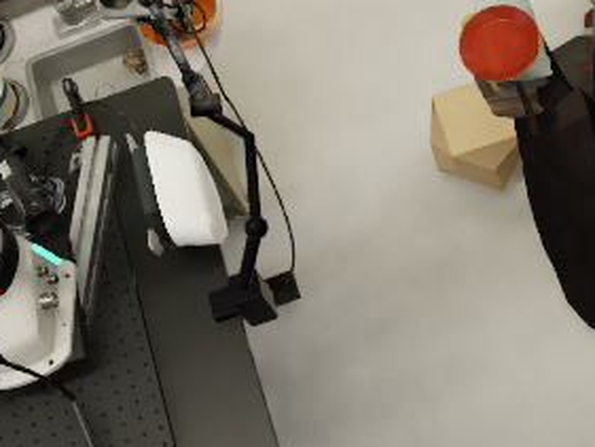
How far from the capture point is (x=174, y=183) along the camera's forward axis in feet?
4.601

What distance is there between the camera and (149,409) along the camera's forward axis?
1.415 m

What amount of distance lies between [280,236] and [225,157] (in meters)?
0.231

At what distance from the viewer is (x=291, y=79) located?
8.457 ft

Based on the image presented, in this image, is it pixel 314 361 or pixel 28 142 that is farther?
pixel 314 361

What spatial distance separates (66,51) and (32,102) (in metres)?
0.132

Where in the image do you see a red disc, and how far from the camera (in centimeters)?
(507, 49), 163.9 centimeters

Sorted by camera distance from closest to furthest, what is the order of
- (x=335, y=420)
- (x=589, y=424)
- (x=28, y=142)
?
(x=28, y=142), (x=589, y=424), (x=335, y=420)

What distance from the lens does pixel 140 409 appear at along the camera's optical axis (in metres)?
1.418

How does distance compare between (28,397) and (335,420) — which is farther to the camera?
(335,420)

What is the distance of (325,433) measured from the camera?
6.989ft

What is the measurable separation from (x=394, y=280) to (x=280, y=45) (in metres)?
0.778

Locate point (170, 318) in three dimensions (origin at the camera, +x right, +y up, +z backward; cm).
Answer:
(-18.8, -14.4, -148.4)

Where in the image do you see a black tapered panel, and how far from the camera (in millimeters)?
[555, 117], 1614 millimeters

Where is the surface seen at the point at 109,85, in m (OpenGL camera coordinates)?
(-0.383, 0.284, -2.060)

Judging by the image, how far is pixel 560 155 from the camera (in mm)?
1647

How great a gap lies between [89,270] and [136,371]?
0.174 m

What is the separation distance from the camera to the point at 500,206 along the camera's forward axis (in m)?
2.263

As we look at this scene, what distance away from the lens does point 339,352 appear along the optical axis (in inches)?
86.78
